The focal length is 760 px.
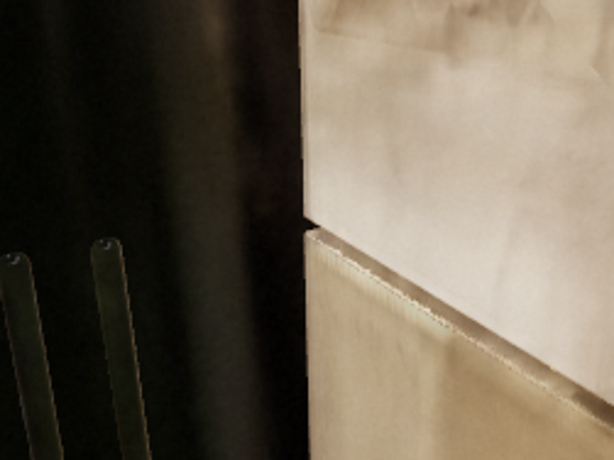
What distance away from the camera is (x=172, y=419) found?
0.215 metres

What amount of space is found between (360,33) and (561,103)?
0.055m

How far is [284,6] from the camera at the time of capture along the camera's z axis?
0.192 m

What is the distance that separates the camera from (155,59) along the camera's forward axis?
179 mm

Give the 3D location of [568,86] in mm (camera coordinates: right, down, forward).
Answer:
(40, -22, 117)

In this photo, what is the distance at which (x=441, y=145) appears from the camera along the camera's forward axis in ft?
0.480

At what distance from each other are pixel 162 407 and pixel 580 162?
0.451 ft

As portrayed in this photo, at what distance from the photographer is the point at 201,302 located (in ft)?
0.682

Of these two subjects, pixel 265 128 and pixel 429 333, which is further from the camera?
pixel 265 128

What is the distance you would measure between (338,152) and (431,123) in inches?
1.41

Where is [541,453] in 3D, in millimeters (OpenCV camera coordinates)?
(41, 39, 141)

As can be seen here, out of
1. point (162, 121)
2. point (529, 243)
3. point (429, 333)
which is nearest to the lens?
point (529, 243)

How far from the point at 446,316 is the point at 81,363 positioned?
95 millimetres

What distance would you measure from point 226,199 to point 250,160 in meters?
0.012

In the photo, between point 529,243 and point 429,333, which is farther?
point 429,333

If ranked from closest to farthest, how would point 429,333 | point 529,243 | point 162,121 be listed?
point 529,243
point 429,333
point 162,121

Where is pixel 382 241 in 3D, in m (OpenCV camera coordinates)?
(0.017, 0.002, 0.171)

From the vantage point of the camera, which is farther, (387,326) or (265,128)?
(265,128)

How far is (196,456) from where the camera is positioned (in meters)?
0.224

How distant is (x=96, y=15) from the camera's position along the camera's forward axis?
0.168 metres

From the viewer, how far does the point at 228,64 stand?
0.189m

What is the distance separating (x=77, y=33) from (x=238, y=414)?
0.119m

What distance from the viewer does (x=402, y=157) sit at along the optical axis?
6.22 inches
